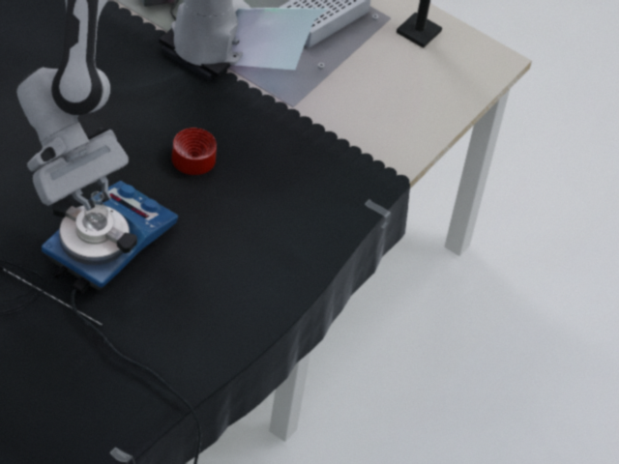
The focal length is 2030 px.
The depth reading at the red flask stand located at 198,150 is 4.5 m.
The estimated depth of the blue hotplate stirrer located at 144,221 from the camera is 4.3 m.
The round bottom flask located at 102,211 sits 4.1 m from the camera.
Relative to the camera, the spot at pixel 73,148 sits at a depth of 4.1 m.
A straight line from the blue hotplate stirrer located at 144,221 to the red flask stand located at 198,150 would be 0.3 m long.
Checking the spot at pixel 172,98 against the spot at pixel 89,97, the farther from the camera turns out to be the spot at pixel 172,98.
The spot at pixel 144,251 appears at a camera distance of 4.3 m.
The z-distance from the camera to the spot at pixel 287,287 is 4.3 m.
